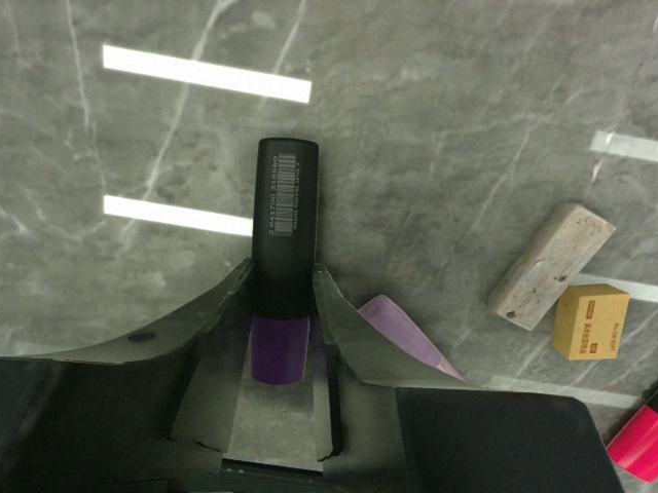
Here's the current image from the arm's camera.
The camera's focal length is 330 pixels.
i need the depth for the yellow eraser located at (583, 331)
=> The camera is 15.3 centimetres from the yellow eraser located at (583, 331).
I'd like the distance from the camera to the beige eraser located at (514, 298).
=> Approximately 14.8 centimetres.
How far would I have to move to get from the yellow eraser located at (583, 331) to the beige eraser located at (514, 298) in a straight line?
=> approx 3.6 centimetres
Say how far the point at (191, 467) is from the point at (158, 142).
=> Somewhere around 11.8 centimetres.
